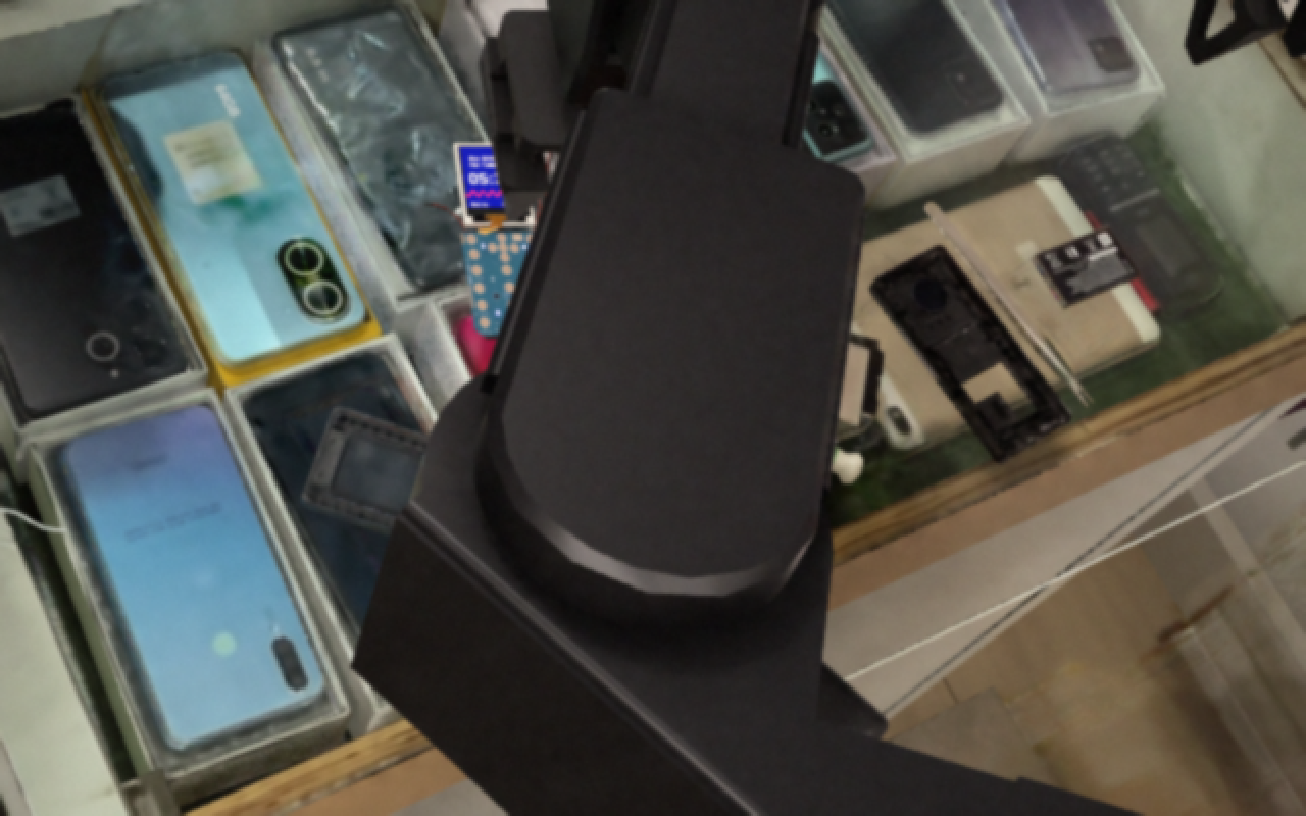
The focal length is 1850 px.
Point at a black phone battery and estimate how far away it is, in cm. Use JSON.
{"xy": [1064, 264], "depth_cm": 97.2}
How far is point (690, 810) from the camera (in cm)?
39.6
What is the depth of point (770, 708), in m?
0.41
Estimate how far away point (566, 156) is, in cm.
49.1
